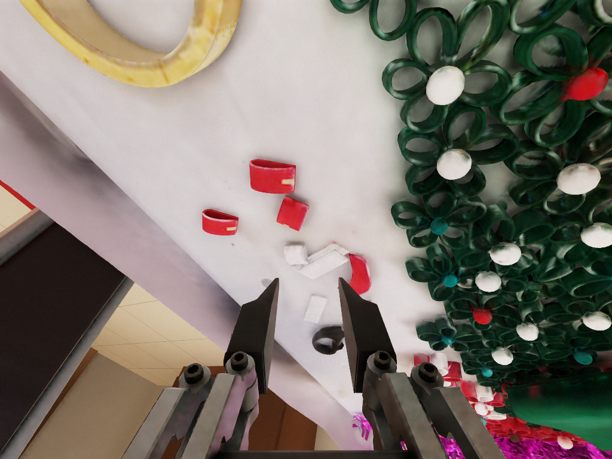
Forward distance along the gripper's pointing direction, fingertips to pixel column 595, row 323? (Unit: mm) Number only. 11
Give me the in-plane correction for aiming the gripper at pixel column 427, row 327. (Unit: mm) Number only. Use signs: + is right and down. (103, 84)
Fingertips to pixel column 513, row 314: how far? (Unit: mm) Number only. 164
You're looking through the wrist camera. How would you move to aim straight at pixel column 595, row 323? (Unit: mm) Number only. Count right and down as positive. (183, 38)
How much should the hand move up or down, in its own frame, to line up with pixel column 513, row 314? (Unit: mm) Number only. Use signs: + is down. 52
